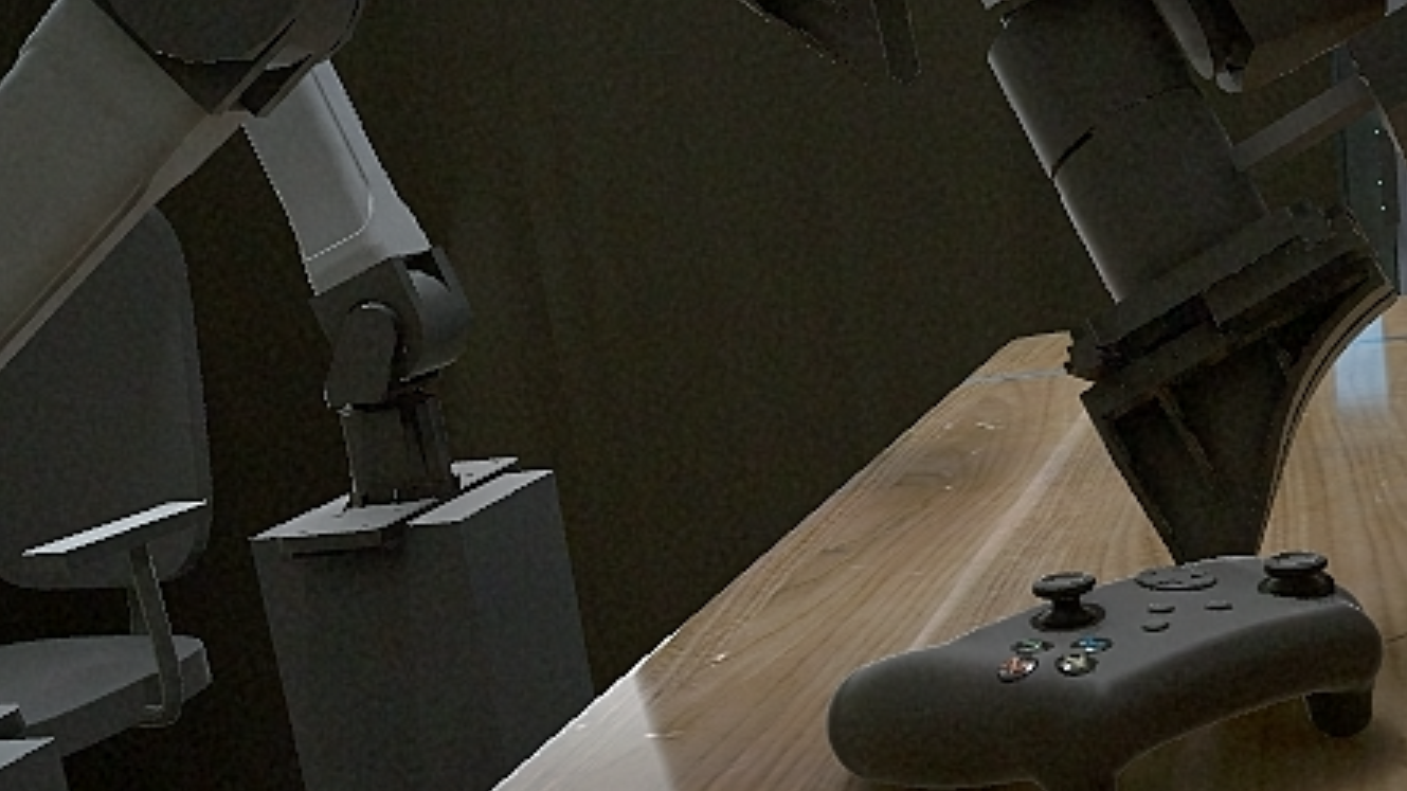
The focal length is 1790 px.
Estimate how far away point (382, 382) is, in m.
1.058
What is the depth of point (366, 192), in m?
1.058
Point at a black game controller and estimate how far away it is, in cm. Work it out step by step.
Location: (1125, 636)
Edges: (863, 778), (1355, 599)
Size in pixels = sqrt((1355 - 863)^2 + (778 - 599)^2) = 524 px
Real size: about 14.3 cm
Distance = focal length * real size / size in pixels = 1790 * 14.3 / 524 = 48.8 cm
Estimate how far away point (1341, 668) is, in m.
0.475
